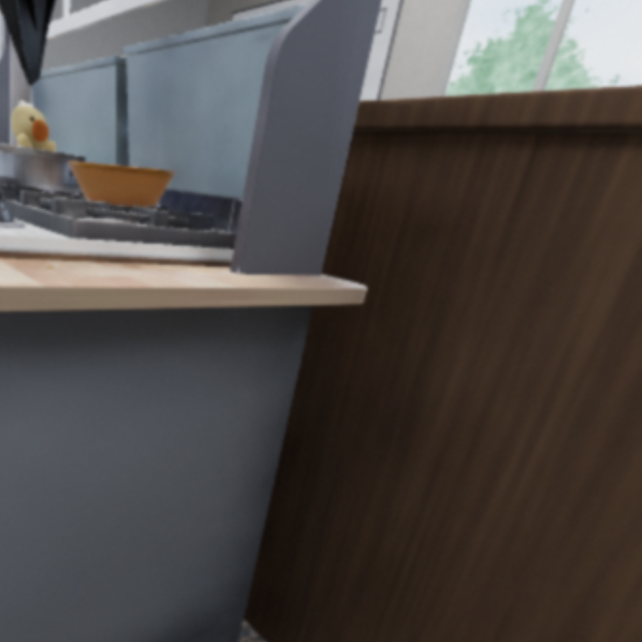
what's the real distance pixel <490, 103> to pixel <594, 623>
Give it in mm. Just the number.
417
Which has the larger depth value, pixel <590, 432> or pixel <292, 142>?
pixel <590, 432>
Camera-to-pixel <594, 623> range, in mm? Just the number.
441
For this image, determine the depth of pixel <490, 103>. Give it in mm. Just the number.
497
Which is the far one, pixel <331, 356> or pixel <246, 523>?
pixel <331, 356>
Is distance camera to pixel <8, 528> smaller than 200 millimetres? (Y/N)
N
